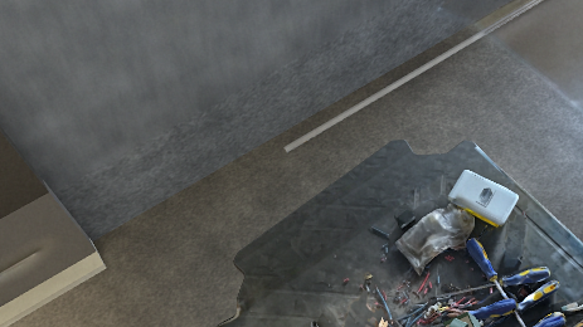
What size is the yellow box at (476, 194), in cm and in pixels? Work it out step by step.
Physical size ≈ 12.3 cm
Edges: (454, 184), (511, 212)
Size in the image = √((511 - 454)² + (212 - 184)²) = 64 px
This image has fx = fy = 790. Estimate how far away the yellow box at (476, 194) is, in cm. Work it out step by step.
Distance from the camera = focal length · physical size / size in the image = 790 · 12.3 / 64 = 151.8 cm
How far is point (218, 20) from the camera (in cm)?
200.0
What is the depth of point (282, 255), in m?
1.555
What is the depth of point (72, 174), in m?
2.096
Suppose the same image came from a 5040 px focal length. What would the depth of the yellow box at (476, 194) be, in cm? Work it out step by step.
Distance from the camera = focal length · physical size / size in the image = 5040 · 12.3 / 64 = 968.6 cm
